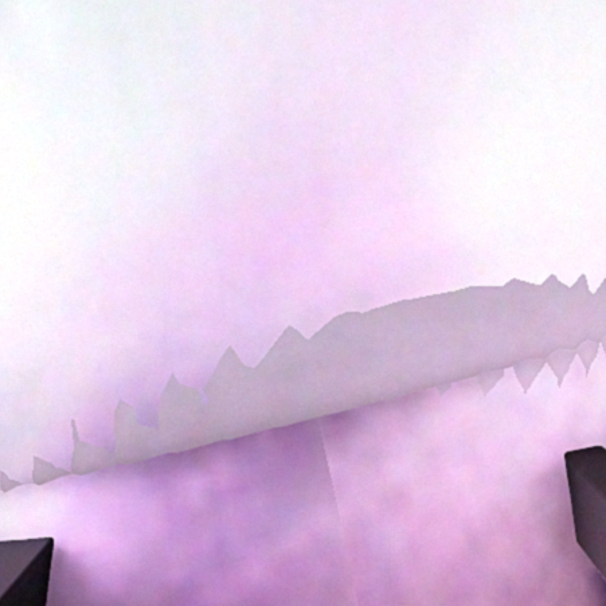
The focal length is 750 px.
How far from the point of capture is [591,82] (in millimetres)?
65

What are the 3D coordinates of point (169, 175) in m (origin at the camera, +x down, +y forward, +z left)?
(-0.011, 0.065, 0.012)

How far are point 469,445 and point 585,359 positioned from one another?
19 millimetres

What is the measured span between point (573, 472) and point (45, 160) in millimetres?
67

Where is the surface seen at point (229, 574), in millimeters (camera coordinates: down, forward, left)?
(28, 83, 8)

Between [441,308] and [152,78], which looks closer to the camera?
[152,78]

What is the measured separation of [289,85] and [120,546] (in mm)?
53

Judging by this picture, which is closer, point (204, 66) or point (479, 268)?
point (204, 66)

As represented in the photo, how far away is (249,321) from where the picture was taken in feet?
0.258

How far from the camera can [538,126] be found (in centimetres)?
6.7

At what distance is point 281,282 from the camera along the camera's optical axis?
0.248 ft

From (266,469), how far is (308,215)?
3.2 cm

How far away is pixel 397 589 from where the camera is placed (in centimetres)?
8.3

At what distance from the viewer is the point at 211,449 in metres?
0.088

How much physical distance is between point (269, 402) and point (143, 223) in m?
0.028

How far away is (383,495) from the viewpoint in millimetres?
86

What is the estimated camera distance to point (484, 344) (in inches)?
3.52

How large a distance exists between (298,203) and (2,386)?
3.7cm

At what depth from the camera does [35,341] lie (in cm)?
7.8

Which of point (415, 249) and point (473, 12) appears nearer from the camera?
point (473, 12)

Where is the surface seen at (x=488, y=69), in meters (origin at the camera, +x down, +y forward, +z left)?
(-0.019, 0.060, -0.015)
